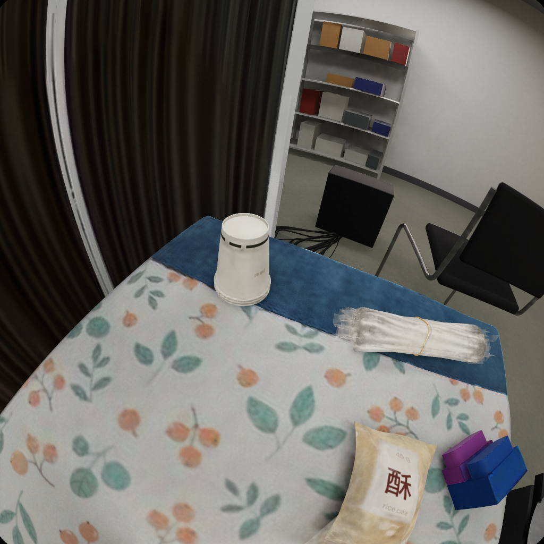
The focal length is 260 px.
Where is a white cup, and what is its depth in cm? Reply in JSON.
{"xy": [249, 265], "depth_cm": 29.1}
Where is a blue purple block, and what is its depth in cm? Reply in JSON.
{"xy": [474, 485], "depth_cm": 13.6}
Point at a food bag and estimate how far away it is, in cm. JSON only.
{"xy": [382, 478], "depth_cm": 15.5}
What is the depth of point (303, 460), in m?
0.20
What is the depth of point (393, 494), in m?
0.14
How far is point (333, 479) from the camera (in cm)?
18.7
